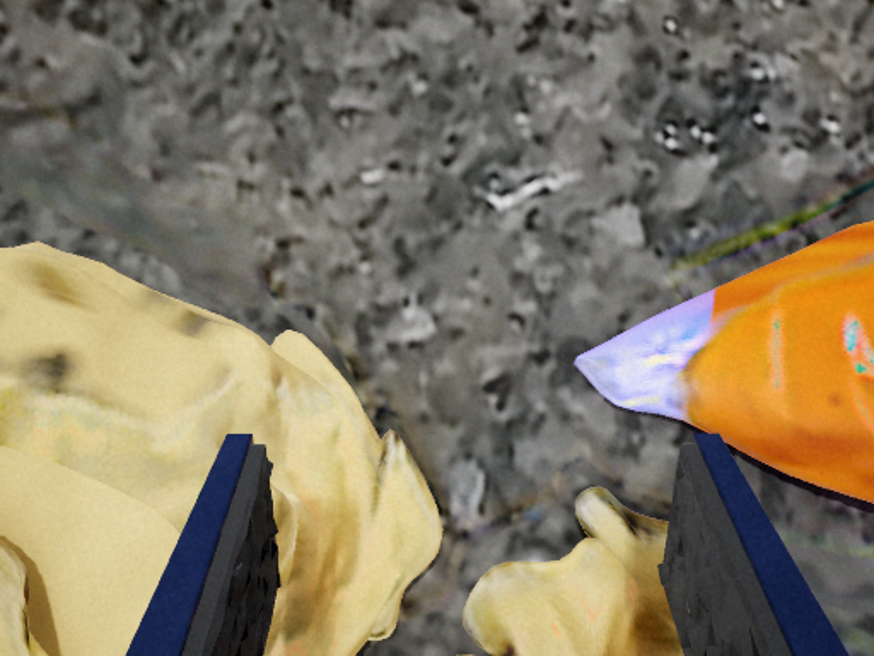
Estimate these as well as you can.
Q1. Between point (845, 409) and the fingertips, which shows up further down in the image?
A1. the fingertips

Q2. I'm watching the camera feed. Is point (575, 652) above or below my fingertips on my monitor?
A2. below

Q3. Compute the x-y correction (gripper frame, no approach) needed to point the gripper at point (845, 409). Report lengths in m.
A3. right by 0.082 m, down by 0.018 m

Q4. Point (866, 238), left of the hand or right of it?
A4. right

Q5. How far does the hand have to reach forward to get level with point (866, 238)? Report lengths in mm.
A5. around 85 mm

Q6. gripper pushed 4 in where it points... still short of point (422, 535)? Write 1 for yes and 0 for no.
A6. 0

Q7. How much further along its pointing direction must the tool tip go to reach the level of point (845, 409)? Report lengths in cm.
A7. around 5.6 cm

